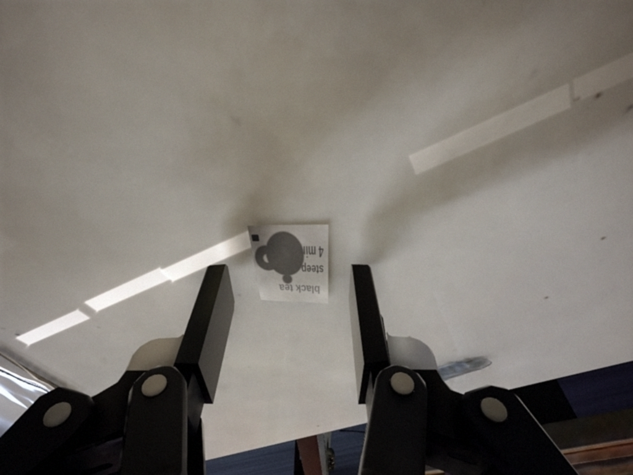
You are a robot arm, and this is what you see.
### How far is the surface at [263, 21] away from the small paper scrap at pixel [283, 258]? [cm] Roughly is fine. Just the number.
7

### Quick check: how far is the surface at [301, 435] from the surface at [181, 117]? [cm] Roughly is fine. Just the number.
20

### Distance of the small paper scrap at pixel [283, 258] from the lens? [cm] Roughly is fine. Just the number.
13

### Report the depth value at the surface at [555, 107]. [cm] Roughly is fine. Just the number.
10

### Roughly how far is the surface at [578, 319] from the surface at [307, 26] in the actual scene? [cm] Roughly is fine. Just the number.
16

